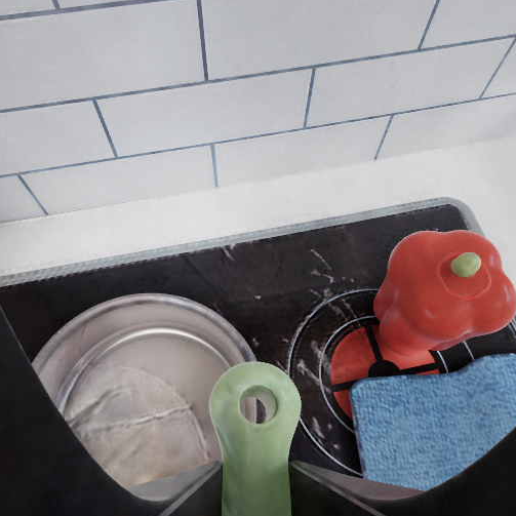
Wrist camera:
Prompt: Looking down the gripper's axis, how far ahead of the tips is the red pepper? Tell me briefly.
Response: Roughly 60 mm.

Prompt: To point the jaws dead-on at the red pepper, how much should they move horizontally and vertically in the gripper's own frame? Tell me briefly.
Response: Jog 72 mm right and 19 mm up.

